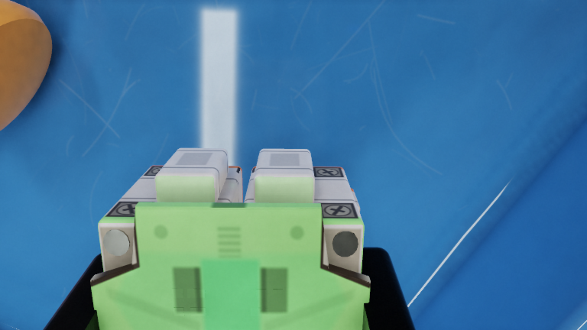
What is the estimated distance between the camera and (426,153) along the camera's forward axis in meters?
0.124

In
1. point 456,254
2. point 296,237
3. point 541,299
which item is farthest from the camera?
point 456,254

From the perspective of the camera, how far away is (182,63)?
0.115 meters

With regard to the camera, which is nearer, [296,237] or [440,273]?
[296,237]

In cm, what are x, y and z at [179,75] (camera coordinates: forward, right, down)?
(11.6, -2.9, -2.3)

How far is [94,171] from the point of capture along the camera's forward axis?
12.6cm

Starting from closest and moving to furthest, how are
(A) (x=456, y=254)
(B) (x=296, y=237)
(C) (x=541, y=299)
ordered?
(B) (x=296, y=237) → (C) (x=541, y=299) → (A) (x=456, y=254)

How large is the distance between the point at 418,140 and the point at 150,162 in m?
0.073

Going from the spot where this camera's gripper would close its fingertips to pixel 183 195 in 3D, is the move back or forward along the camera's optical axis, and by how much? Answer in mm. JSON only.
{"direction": "back", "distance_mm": 18}

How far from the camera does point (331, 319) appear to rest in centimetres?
6.3

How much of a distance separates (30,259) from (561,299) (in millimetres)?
143

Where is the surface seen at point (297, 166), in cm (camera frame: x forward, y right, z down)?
(6.7, 0.1, 0.0)

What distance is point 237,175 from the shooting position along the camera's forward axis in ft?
0.259

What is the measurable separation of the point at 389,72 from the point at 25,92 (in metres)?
0.088

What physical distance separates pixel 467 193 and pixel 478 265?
0.068ft

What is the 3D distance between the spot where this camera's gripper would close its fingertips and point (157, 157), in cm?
5.6

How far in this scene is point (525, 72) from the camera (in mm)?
116

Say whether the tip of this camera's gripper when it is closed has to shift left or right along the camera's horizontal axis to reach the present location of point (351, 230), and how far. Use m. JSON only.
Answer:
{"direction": "right", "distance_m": 0.016}

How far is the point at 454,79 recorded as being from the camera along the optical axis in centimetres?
11.6

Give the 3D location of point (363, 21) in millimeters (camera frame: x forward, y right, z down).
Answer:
(111, 17, -35)

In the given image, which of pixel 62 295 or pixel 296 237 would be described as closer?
pixel 296 237

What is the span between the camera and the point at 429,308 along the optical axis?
138mm

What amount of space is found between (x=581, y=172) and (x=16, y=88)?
0.135 meters

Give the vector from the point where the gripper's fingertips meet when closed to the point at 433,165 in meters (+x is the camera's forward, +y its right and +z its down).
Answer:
(0.042, 0.047, -0.023)

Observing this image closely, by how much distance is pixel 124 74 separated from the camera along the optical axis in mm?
116

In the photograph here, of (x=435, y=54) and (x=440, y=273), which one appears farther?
(x=440, y=273)

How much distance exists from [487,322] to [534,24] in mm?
76
